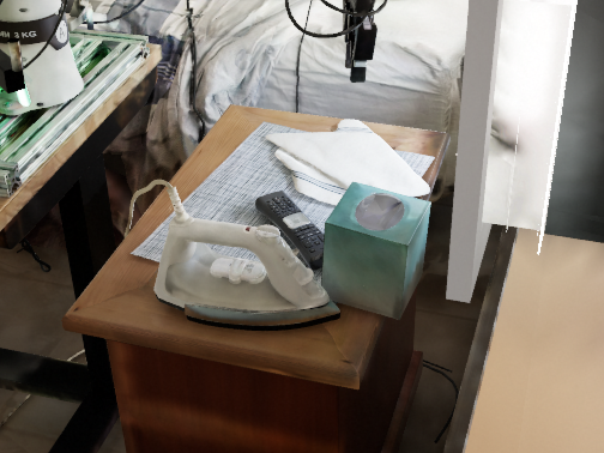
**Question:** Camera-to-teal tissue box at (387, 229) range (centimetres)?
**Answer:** roughly 129cm

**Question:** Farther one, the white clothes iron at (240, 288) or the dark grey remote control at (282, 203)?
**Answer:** the dark grey remote control

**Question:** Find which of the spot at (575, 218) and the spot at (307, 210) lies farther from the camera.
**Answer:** the spot at (307, 210)

